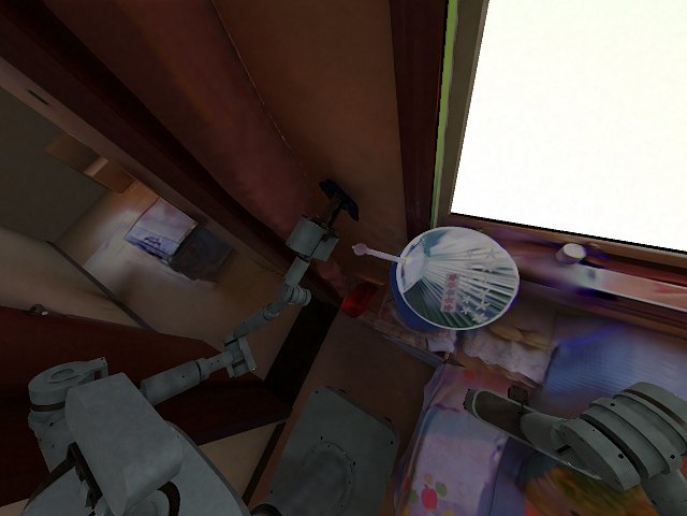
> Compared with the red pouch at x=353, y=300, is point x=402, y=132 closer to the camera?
yes
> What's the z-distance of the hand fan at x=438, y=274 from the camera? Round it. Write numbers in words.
twenty-two inches
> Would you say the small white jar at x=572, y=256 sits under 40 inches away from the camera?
yes
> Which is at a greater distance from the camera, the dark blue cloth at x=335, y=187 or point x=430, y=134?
the dark blue cloth at x=335, y=187
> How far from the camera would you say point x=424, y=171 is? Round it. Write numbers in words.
eighteen inches
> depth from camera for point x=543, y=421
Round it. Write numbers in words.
eleven inches
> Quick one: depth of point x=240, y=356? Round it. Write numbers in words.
thirty inches
